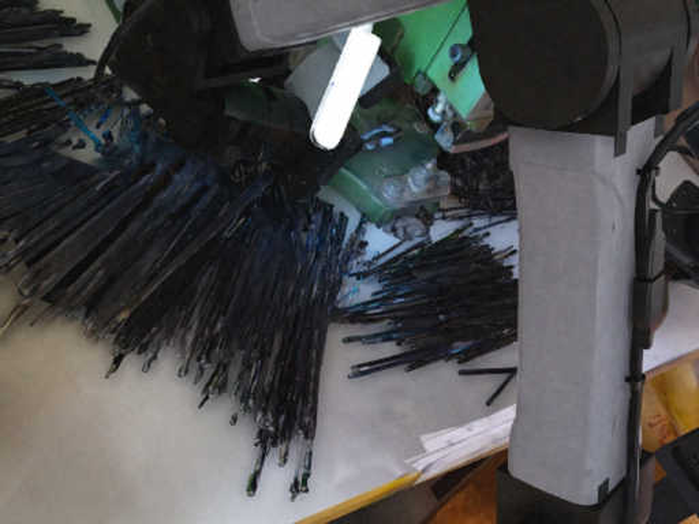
the white paper strip at [473, 444] depth from viewpoint:
24.5 inches
measured depth of the surface at [438, 520]:
52.0 inches
the long black rod at [219, 224] distance from viewpoint:
24.5 inches
farther object (the surface at [578, 78] | the surface at [423, 164]):
The surface at [423, 164]
which nearer the surface at [453, 12] or the surface at [492, 264]:
The surface at [453, 12]
the surface at [522, 335] depth value:
16.9 inches
straight-line distance the surface at [438, 520] to the white paper strip at [473, 444]:
29.6 inches
